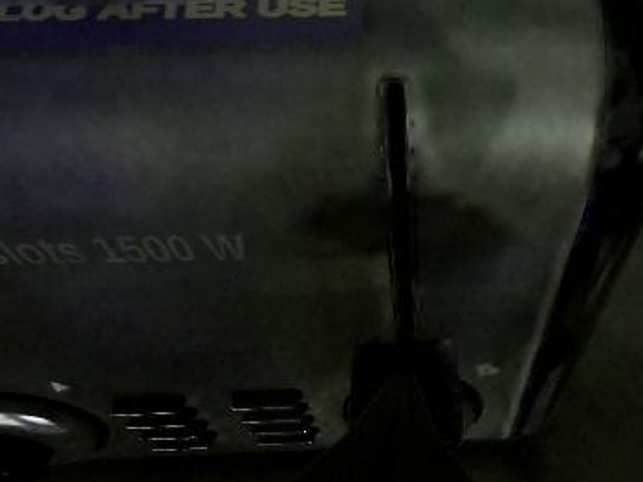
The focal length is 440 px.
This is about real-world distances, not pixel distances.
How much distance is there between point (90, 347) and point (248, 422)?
0.055 metres

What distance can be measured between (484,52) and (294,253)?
0.061 m

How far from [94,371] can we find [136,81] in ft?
0.336

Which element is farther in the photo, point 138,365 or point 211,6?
point 138,365

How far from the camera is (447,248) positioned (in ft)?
0.327

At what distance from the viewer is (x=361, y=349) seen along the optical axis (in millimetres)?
132

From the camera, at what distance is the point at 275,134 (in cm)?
8.9

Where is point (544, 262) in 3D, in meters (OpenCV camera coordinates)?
(0.057, 0.005, 0.099)

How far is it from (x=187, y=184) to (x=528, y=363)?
11.3cm

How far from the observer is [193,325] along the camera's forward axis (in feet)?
0.442

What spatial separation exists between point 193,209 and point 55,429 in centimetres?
12.0

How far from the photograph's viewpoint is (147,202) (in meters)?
0.103

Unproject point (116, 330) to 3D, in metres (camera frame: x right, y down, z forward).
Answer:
(-0.052, 0.025, 0.141)

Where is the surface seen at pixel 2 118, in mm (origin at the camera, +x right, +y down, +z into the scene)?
(-56, -24, 100)

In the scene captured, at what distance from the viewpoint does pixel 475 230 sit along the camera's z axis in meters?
0.094

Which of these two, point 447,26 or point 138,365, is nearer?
point 447,26

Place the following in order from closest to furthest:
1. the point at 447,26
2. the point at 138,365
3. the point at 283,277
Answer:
the point at 447,26, the point at 283,277, the point at 138,365

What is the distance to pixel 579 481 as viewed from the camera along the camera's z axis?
16.8 cm

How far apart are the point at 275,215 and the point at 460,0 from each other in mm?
58

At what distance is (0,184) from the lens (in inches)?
4.17

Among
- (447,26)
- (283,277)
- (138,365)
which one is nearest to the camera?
(447,26)

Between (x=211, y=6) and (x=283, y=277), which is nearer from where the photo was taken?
(x=211, y=6)

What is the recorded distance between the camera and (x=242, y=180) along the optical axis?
9.5 cm
